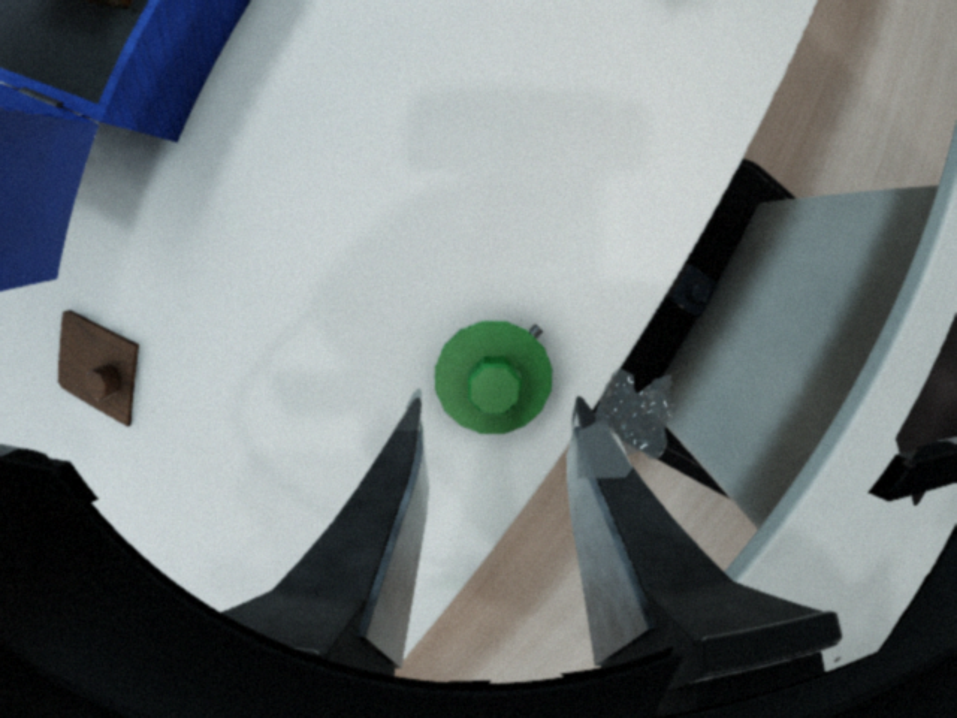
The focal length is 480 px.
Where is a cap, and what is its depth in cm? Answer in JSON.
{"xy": [488, 374], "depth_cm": 14.2}
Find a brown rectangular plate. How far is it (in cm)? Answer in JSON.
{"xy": [99, 353], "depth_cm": 16.4}
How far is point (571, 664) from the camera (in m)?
1.145
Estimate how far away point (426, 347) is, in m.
0.166
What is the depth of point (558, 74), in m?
0.144
